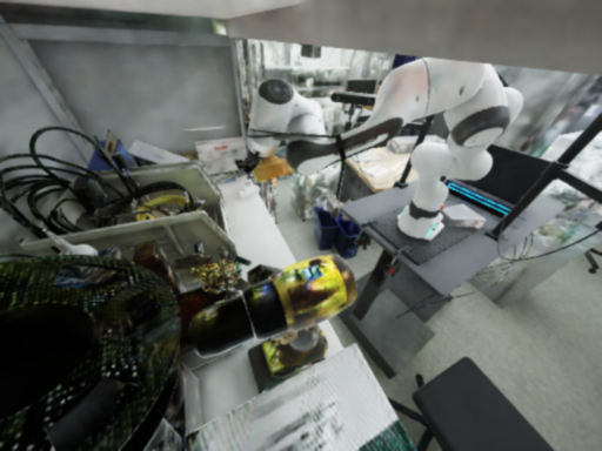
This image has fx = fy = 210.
I'd like the distance from the camera to the point at column 179, row 244. Answer in millimeters. Leave out the unit.

391

What is the Euclidean distance between the gold tinsel at column 187, row 268 and the black cable at column 121, row 203 in millimeters? Leave out the unit.

238

Is the gold tinsel at column 187, row 268 in front of the black cable at column 121, row 203, as seen from the camera?

yes

Calculate the distance from the point at column 436, row 148 to the point at column 332, row 412. Answer in millimeters. Leave out the unit.

833

Need to know the nearer one: the point at column 69, row 296 or the point at column 359, row 391.

point at column 69, row 296

Work out how far the point at column 332, row 412 is from the camera's viewpoint. Answer in millimeters. Leave out the unit.

240

Check whether the point at column 273, row 349 lies at a greater depth than the point at column 436, row 148.

no

